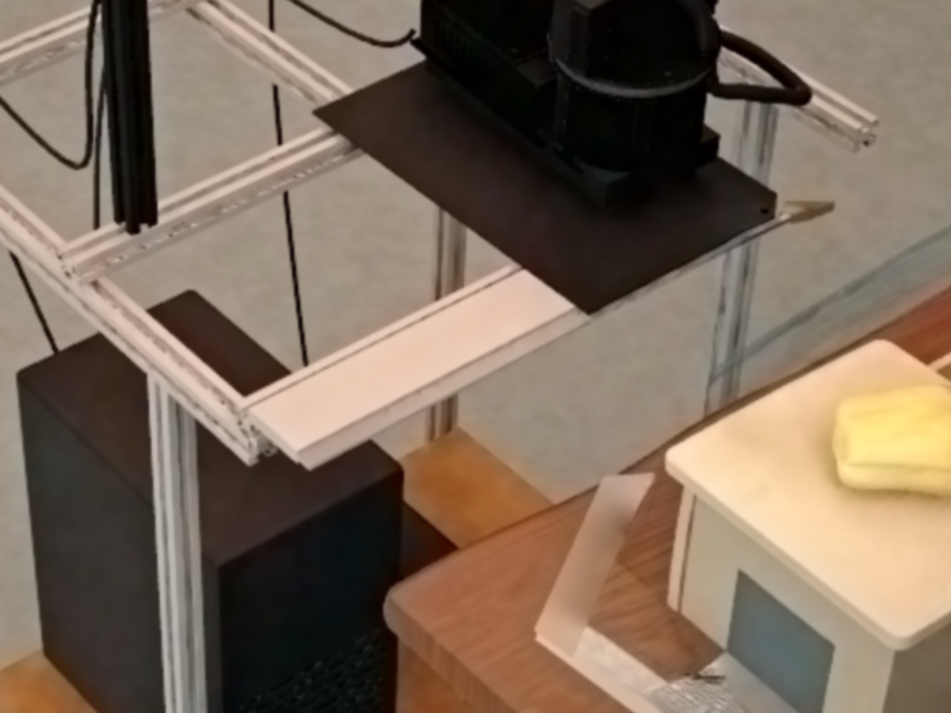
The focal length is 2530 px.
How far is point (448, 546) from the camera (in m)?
2.035
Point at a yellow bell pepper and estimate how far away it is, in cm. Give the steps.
Position in the image: (941, 440)
Edge pixels: (913, 490), (921, 385)
Size in the image = sqrt((921 - 913)^2 + (490 - 385)^2) = 105 px
True size: about 4.9 cm
Depth = focal length * true size / size in the image = 2530 * 4.9 / 105 = 118.1 cm
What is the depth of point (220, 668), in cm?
172.5
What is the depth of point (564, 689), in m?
1.236
